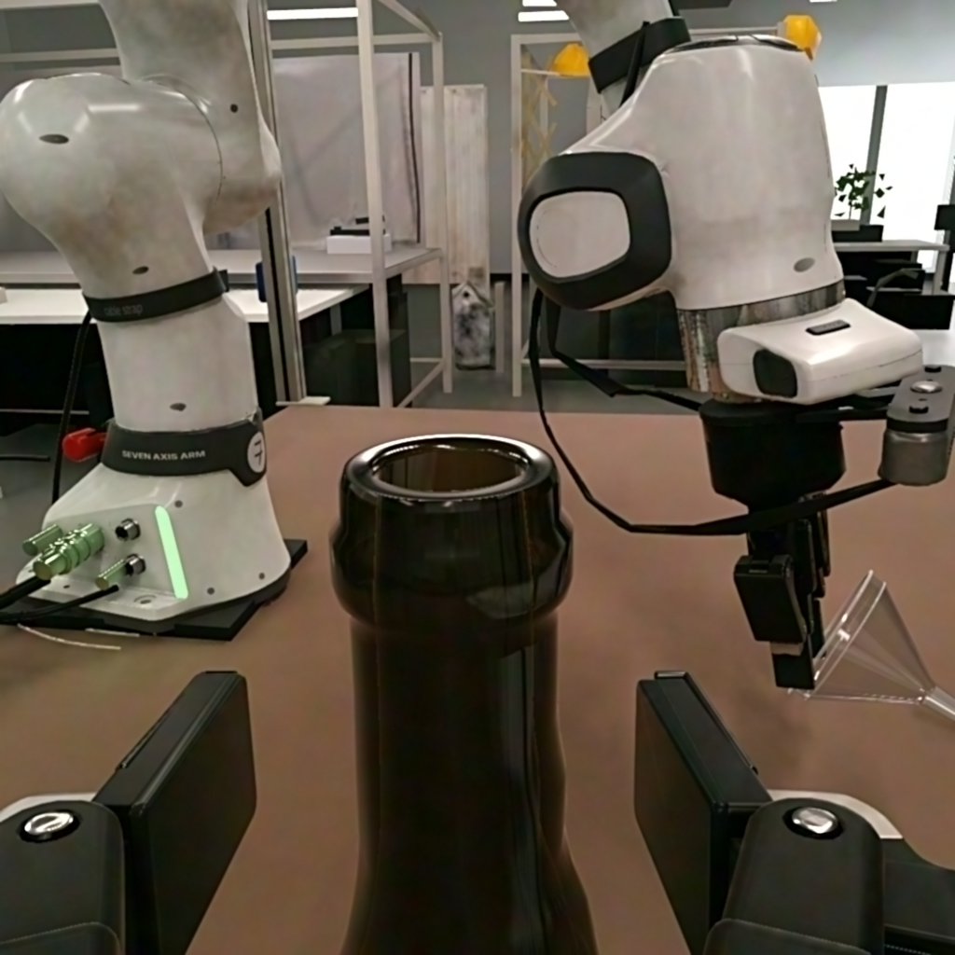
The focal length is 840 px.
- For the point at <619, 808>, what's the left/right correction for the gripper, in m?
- 0.084 m to the right
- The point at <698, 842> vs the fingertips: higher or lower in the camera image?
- lower
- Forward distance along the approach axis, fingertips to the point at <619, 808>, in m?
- approx. 0.321 m
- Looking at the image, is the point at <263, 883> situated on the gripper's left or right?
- left
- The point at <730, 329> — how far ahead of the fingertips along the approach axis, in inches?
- approx. 12.6 in
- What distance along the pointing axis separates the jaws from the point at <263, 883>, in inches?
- approx. 10.7 in
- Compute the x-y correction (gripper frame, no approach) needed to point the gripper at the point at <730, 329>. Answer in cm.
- 13.5 cm to the right; 7.2 cm up
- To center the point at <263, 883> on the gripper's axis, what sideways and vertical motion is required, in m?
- 0.104 m to the left; 0.206 m down
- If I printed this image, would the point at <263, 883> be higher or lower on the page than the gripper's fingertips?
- lower
